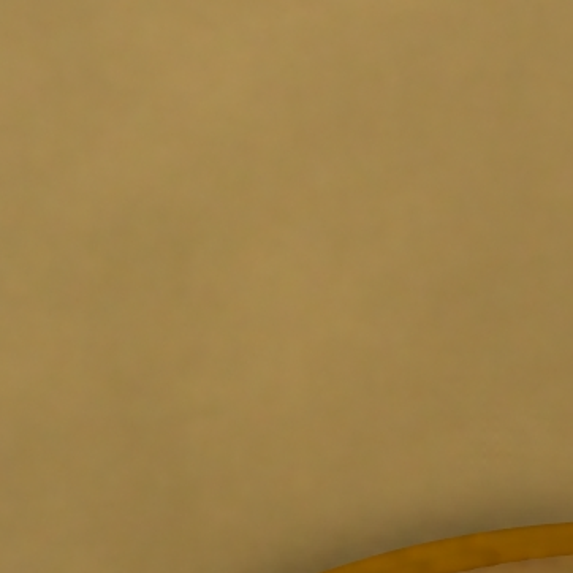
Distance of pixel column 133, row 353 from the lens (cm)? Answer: 12.1cm
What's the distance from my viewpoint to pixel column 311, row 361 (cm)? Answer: 12.3cm
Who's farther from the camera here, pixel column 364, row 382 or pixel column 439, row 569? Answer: pixel column 364, row 382
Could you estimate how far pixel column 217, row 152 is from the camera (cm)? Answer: 12.3cm
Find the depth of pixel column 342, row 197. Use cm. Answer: 12.4cm
